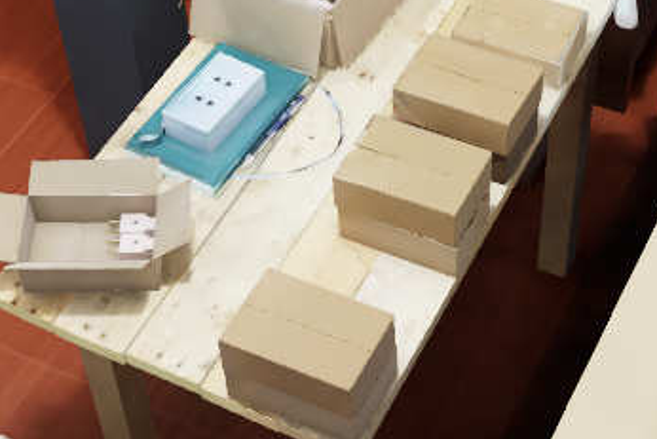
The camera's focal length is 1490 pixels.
* **the carton located at (337, 365) physical width:** 0.15 metres
* **far object the white socket panel vs the carton located at (337, 365):** The white socket panel
